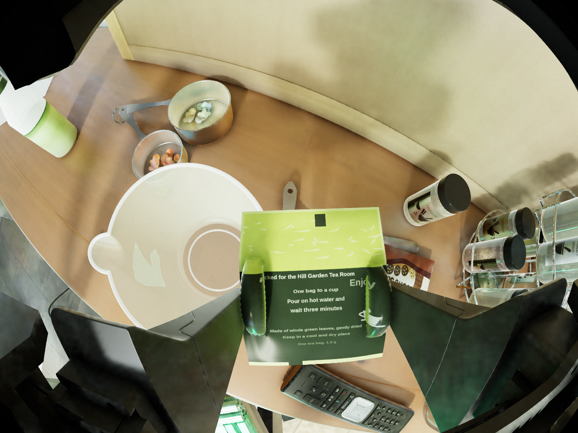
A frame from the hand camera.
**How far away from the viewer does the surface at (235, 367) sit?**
Close to 239mm.

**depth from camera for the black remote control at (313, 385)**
I'd estimate 221mm.

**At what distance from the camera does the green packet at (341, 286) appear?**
Its depth is about 102mm.

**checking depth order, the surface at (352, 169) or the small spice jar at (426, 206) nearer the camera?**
Looks like the small spice jar at (426, 206).

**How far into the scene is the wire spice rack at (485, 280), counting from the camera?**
It's 275mm away.

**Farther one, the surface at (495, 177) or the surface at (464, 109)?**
The surface at (495, 177), it's more distant.

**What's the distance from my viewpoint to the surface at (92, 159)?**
278mm.

